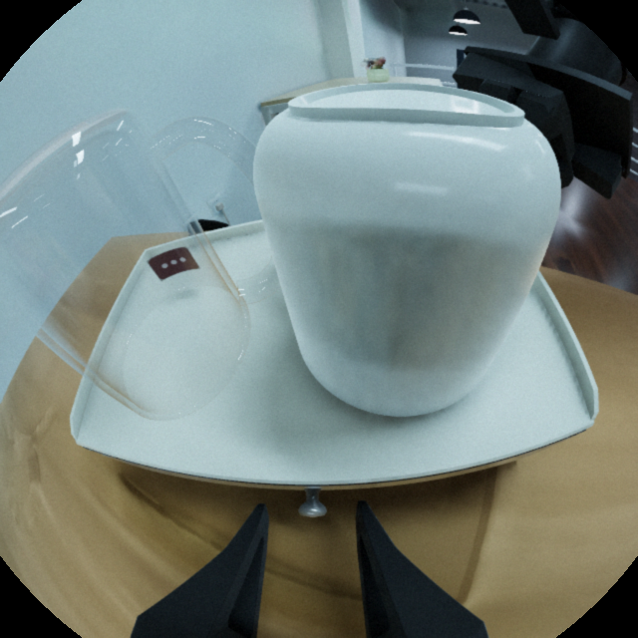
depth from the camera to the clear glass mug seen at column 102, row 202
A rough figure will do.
I'd estimate 4 cm.
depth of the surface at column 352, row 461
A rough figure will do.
I'd estimate 8 cm.
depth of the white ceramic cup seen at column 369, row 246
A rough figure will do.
I'd estimate 4 cm.
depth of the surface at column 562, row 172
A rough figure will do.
I'd estimate 9 cm.
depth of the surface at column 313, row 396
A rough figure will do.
I'd estimate 9 cm.
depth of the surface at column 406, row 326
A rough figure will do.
I'd estimate 5 cm.
